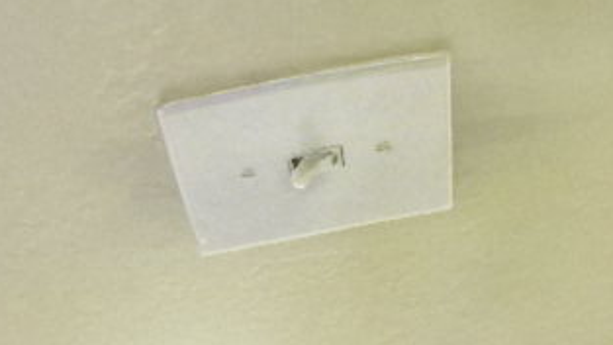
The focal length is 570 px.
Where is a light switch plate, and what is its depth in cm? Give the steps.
Pixel: (398, 175)
Endpoints: (176, 180), (450, 127)
Size in pixels = √((450 - 176)² + (180 - 127)²) = 279 px
Physical size ≈ 12.2 cm
Depth = focal length · physical size / size in pixels = 570 · 12.2 / 279 = 24.9 cm
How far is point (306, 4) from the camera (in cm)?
21.1
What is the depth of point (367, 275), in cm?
29.3
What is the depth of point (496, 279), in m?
0.31
